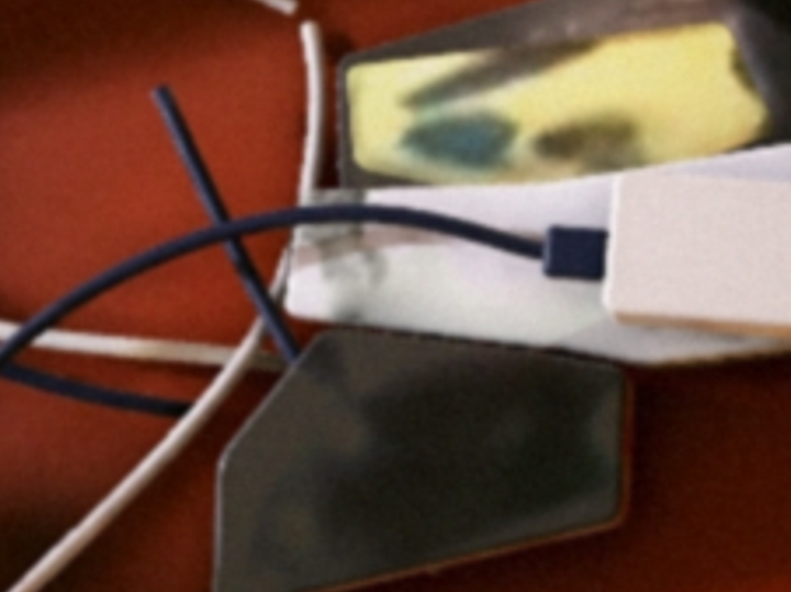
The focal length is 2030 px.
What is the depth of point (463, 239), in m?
0.436
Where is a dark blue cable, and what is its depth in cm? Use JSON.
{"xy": [561, 243], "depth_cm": 42.1}
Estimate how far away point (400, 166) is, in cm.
44.9
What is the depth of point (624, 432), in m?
0.420
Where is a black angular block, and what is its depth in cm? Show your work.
Position in the image: (309, 516)
Endpoints: (217, 488), (632, 391)
Apparent size = √((632 - 217)² + (488 - 391)²) = 426 px
Actual size ≈ 8.8 cm
Depth = focal length × actual size / apparent size = 2030 × 8.8 / 426 = 41.9 cm
